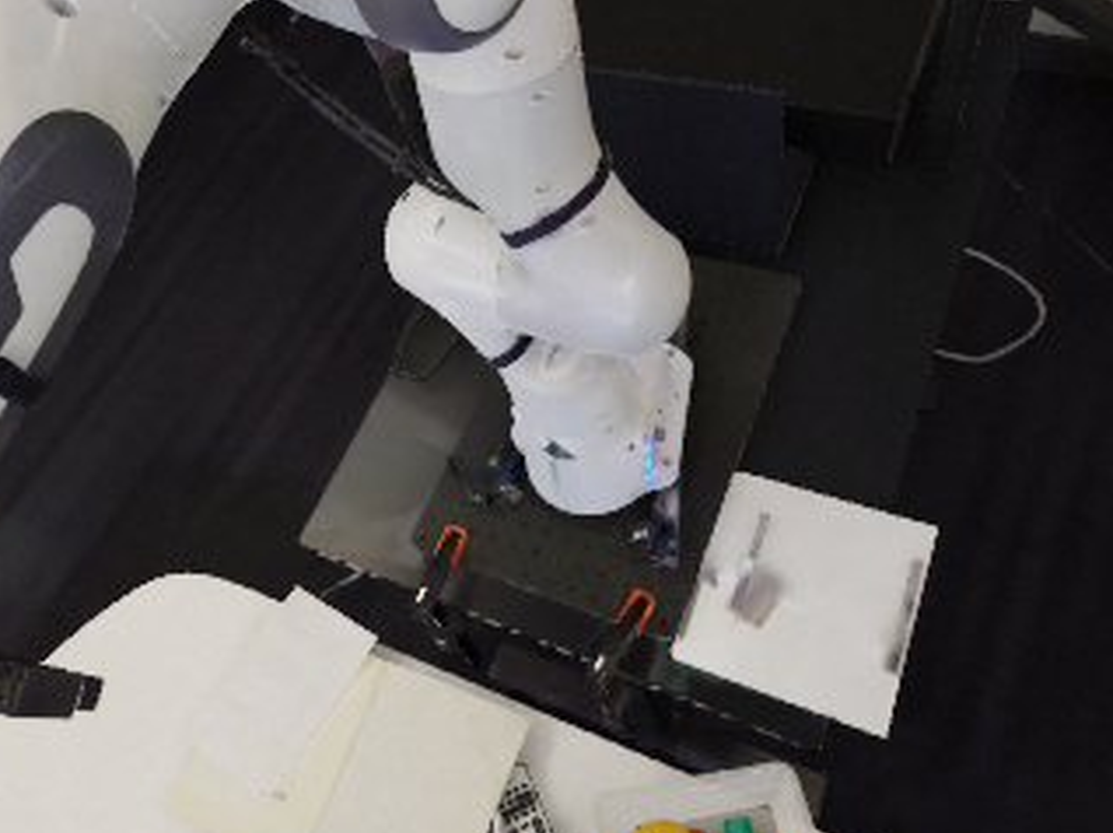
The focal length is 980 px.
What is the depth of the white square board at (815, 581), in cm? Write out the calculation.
True span ≈ 21.1 cm
Opposite edges: (777, 697), (842, 501)
Span in the image = √((842 - 777)² + (697 - 501)²) = 206 px
Distance from the camera = focal length · true span / span in the image = 980 · 21.1 / 206 = 100.4 cm
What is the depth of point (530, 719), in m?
1.090
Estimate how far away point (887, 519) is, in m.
0.983
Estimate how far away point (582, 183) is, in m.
0.672
